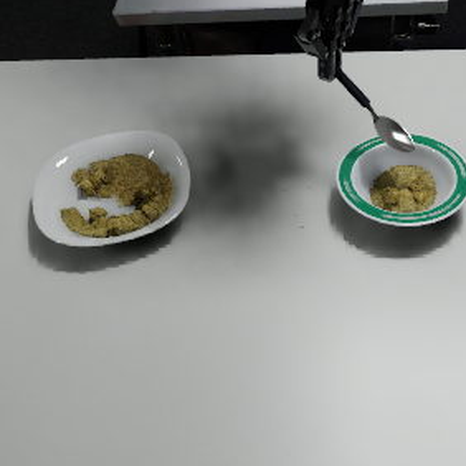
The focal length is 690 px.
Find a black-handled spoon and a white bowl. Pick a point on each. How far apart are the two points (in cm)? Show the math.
Black-handled spoon: at (389, 128), depth ≈ 88.0 cm
White bowl: at (53, 184), depth ≈ 95.8 cm
Offset across the image ≈ 45.2 cm
Depth offset = 95.8 - 88.0 = 7.8 cm
Total distance = √(offset across the image² + depth offset²) = √(45.2² + 7.8²) = 45.9 cm
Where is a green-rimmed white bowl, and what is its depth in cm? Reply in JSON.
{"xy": [359, 157], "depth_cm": 90.5}
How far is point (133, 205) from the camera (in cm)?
94.9
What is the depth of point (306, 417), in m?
0.72
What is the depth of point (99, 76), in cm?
116.7
